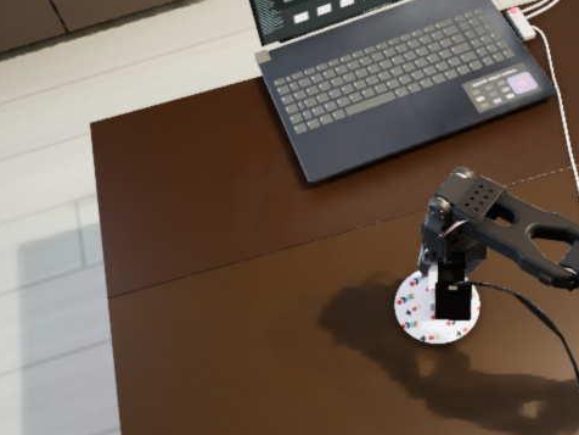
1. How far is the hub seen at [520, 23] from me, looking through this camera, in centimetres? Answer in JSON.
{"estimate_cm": 113.1}
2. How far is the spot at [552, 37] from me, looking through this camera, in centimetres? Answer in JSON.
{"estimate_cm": 112.2}
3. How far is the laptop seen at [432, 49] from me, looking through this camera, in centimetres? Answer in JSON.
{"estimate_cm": 111.9}
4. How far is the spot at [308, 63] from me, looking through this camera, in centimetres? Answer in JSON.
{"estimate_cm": 114.4}
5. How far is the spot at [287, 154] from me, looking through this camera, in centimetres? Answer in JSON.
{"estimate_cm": 108.5}
